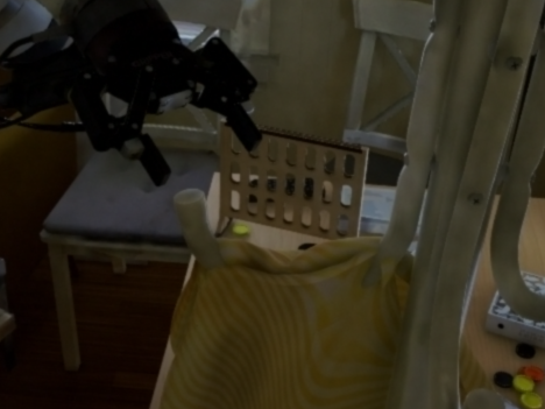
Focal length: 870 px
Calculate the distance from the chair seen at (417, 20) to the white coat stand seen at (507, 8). roughly 6.3 ft
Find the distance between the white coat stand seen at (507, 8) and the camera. Its depth is about 1.3 ft.
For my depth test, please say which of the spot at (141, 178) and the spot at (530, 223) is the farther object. The spot at (141, 178), I'd say.
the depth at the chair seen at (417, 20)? It's 7.5 ft away.
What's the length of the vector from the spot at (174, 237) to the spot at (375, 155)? Somewhere around 2.2 ft.
